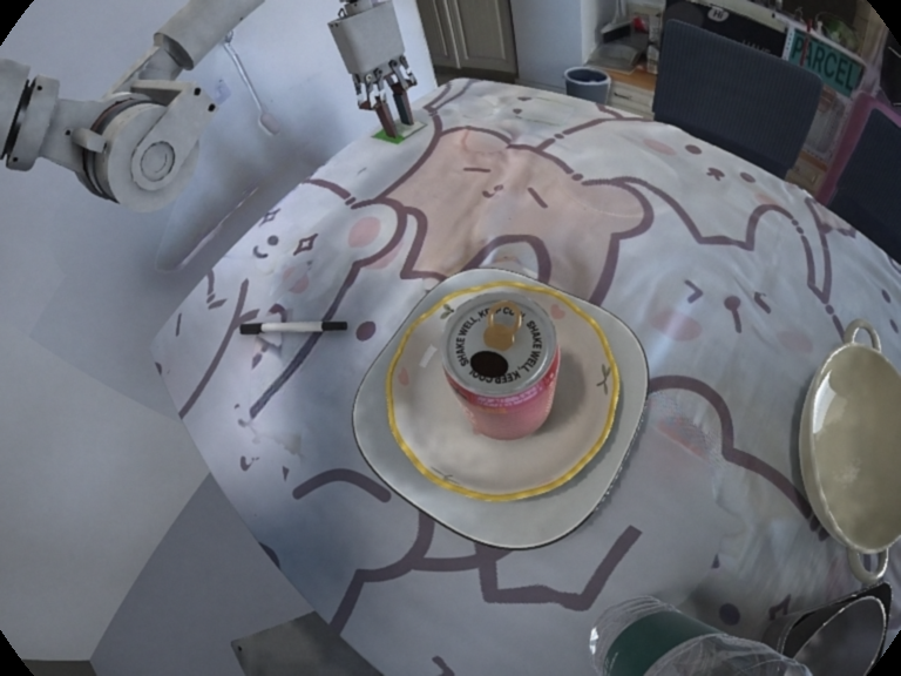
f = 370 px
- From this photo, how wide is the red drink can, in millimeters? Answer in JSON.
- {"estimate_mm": 58}
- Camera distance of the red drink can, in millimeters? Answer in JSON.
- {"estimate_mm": 183}
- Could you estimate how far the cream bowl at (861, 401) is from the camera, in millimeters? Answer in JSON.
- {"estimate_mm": 182}
